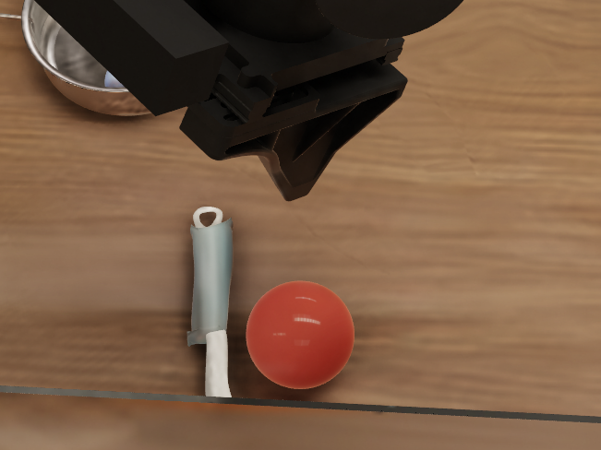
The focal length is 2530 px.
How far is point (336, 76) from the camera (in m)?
0.955
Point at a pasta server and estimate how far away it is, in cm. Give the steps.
Pixel: (213, 331)
Opposite edges: (193, 301), (228, 302)
Size in the image = √((228 - 193)² + (302 - 301)²) = 35 px
Physical size ≈ 1.6 cm
Distance = focal length · physical size / size in the image = 2530 · 1.6 / 35 = 115.7 cm
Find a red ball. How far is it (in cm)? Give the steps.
Pixel: (310, 353)
Opposite edges: (246, 335), (354, 335)
Size in the image = 354 - 246 = 108 px
Physical size ≈ 4.5 cm
Distance = focal length · physical size / size in the image = 2530 · 4.5 / 108 = 105.4 cm
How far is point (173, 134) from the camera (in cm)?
116.0
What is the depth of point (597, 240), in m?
1.113
